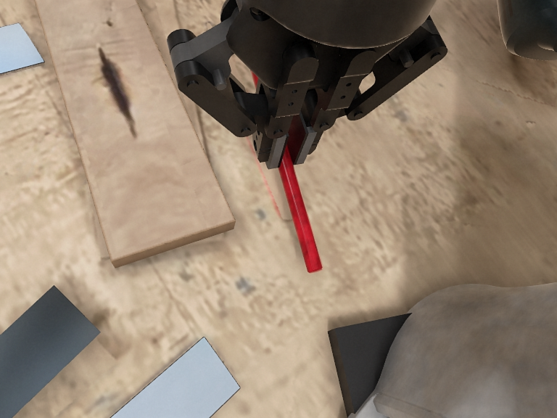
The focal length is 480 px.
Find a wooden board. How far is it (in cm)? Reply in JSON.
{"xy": [117, 97], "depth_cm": 30.8}
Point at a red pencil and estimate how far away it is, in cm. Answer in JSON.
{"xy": [312, 255], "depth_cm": 26.9}
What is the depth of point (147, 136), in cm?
30.3
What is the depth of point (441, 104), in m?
0.371
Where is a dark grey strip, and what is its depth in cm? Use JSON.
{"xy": [54, 323], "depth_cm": 24.6}
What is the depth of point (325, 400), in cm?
28.3
